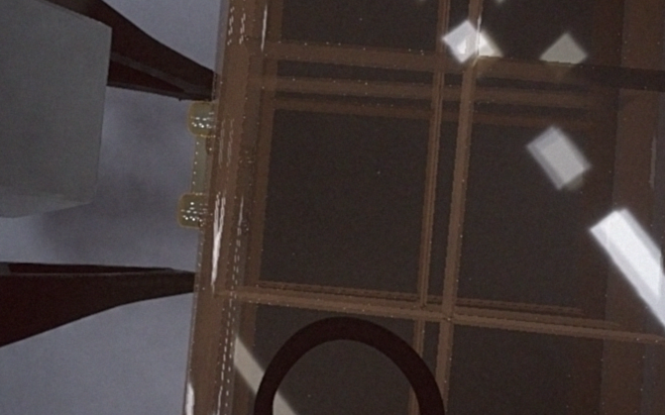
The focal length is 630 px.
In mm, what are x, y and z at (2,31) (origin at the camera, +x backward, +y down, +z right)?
(-85, -24, -45)

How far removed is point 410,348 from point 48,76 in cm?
9.4

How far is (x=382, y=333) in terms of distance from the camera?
0.142 meters

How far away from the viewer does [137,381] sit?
25.5 cm

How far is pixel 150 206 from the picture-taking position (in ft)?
0.853

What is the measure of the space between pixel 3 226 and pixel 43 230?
0.68 inches

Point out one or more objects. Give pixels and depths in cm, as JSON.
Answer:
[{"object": "black ring", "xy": [407, 353], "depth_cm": 14.1}]

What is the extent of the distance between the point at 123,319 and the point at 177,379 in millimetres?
34

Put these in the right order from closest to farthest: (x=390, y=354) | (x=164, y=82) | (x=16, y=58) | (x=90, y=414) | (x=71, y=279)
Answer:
(x=16, y=58) < (x=390, y=354) < (x=71, y=279) < (x=164, y=82) < (x=90, y=414)

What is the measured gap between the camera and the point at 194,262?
0.846 ft

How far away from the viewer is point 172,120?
26.2 centimetres

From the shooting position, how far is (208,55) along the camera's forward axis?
264 mm

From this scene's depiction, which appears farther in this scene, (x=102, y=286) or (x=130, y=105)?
(x=130, y=105)

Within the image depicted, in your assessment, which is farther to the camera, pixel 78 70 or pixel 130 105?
pixel 130 105

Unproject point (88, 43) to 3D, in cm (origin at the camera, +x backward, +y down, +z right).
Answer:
(-9.6, -2.5, -3.7)

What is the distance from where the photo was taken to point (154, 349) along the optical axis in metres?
0.256

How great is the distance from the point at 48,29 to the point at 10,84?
0.034ft

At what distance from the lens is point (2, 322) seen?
0.150 meters
